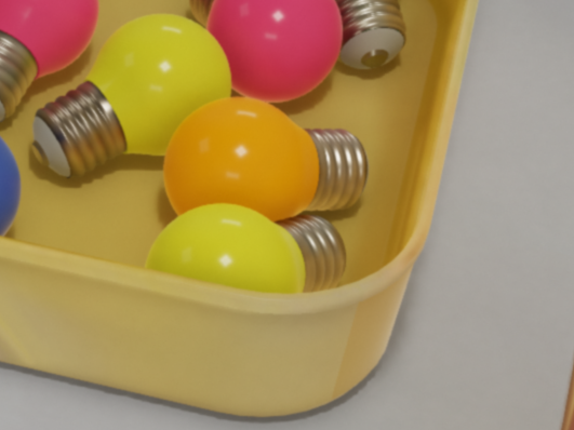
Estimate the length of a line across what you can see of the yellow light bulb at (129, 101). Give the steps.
Real span ≈ 6.3 cm
Opposite edges: (54, 170), (208, 31)
Span in pixels = √((208 − 54)² + (170 − 31)²) = 207 px
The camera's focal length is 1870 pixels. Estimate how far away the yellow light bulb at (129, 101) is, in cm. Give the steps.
Distance = focal length × real span ÷ span in pixels = 1870 × 6.3 ÷ 207 = 56.9 cm
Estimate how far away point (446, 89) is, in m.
0.540
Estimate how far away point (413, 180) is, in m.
0.583
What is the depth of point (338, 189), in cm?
55.9
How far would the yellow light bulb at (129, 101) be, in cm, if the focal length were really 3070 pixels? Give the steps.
Distance = focal length × real span ÷ span in pixels = 3070 × 6.3 ÷ 207 = 93.4 cm
